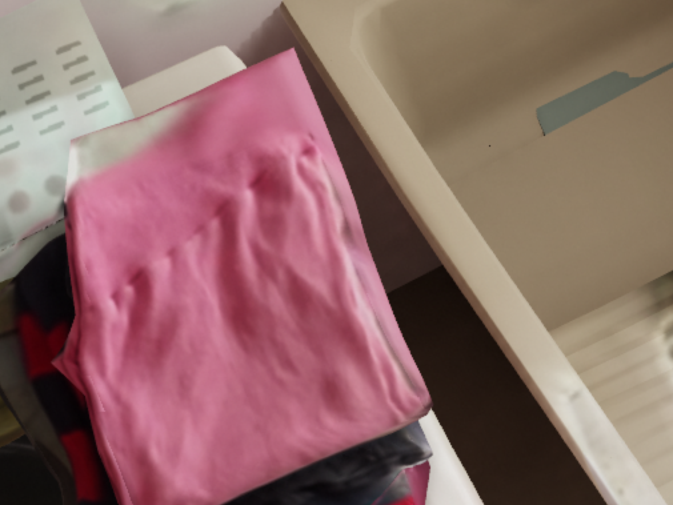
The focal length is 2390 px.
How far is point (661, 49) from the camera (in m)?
2.244
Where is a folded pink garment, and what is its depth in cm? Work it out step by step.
Position in the image: (205, 232)
Edge pixels: (136, 117), (285, 476)
Size in the image = sqrt((285 - 136)**2 + (476 - 117)**2) = 389 px
Actual size ~ 27.5 cm
Depth = focal length * actual size / size in the image = 2390 * 27.5 / 389 = 169.0 cm
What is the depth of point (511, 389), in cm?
267.4
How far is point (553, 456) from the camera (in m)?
2.641
